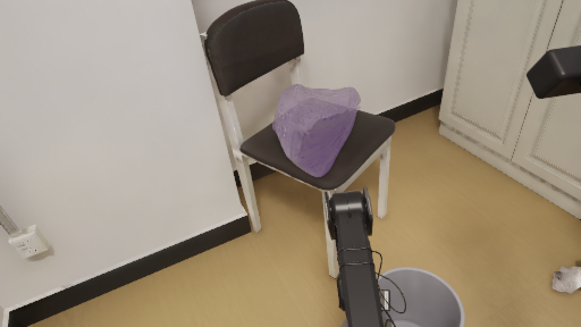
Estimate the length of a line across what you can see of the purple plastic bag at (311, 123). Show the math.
Actual size ≈ 23.4 cm
Edge pixels: (275, 110), (347, 137)
Apparent size = √((347 − 275)² + (137 − 110)²) = 77 px
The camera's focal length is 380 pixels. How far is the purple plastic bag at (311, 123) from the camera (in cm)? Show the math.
Distance = focal length × actual size ÷ apparent size = 380 × 23.4 ÷ 77 = 115.5 cm
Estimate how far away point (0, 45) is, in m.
0.84
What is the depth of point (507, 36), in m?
1.36
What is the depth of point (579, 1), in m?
1.12
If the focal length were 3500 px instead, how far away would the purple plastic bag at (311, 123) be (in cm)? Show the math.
Distance = focal length × actual size ÷ apparent size = 3500 × 23.4 ÷ 77 = 1063.6 cm
